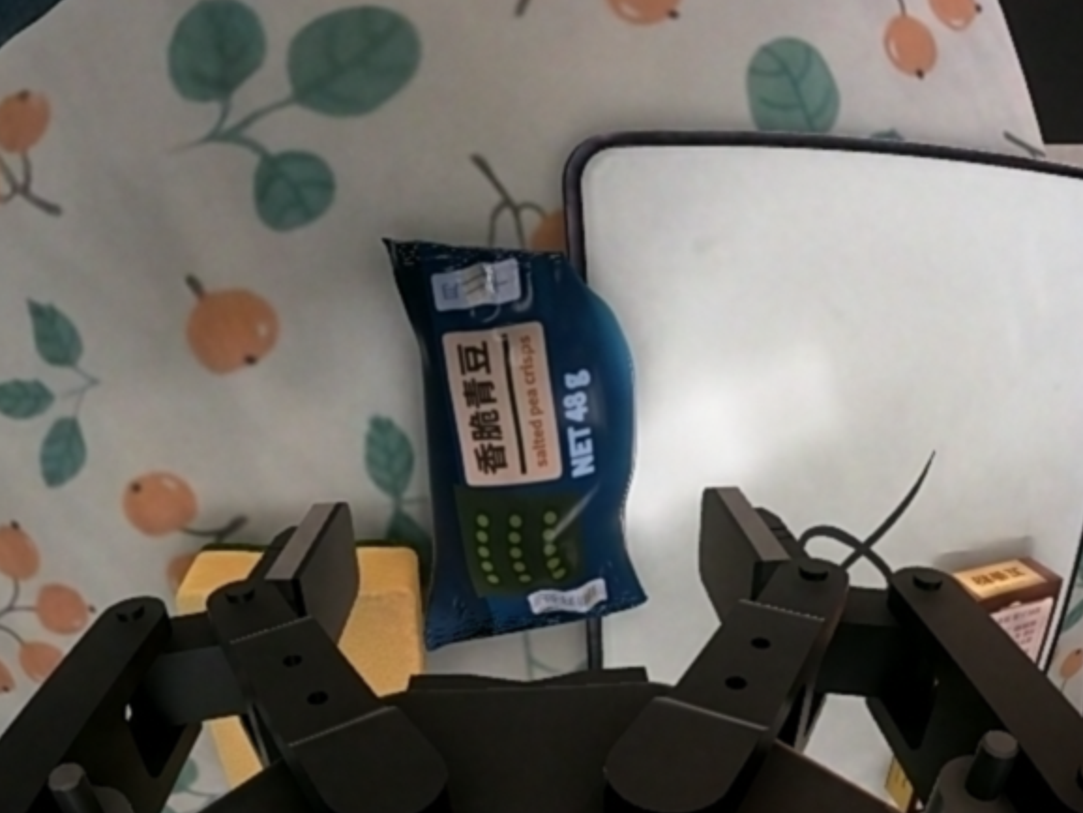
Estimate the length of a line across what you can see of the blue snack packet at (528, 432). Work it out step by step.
True size ≈ 5.5 cm
Endpoints: (425, 443), (636, 421)
Size in pixels = √((636 - 425)² + (443 - 421)²) = 212 px
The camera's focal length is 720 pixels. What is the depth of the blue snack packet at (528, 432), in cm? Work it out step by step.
Depth = focal length × true size / size in pixels = 720 × 5.5 / 212 = 18.7 cm
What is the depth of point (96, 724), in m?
0.08
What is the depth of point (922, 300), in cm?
20.7
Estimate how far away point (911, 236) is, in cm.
19.9
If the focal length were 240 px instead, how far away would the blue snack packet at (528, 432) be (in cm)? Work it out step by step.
Depth = focal length × true size / size in pixels = 240 × 5.5 / 212 = 6.2 cm
